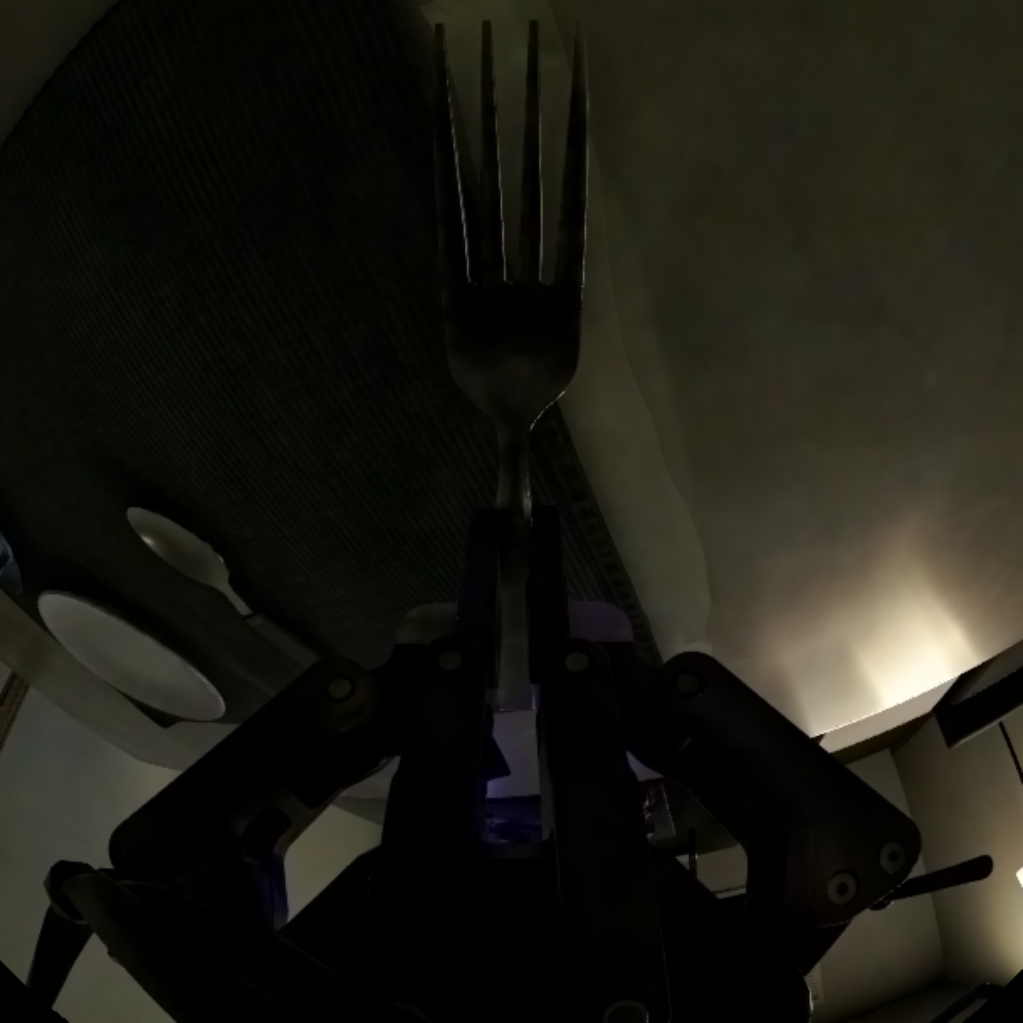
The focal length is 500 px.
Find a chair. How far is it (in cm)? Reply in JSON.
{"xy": [12, 686], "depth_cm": 38.4}
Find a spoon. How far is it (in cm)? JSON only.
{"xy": [187, 550], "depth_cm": 17.0}
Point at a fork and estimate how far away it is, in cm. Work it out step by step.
Pixel: (524, 328)
Endpoints: (448, 365), (577, 365)
Apparent size = 577 - 448 = 129 px
Real size: about 2.4 cm
Distance from the camera = focal length * real size / apparent size = 500 * 2.4 / 129 = 9.3 cm
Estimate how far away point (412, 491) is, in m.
0.151
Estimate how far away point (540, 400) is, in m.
0.095
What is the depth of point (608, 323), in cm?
12.2
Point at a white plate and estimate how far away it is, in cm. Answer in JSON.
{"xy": [126, 644], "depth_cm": 22.9}
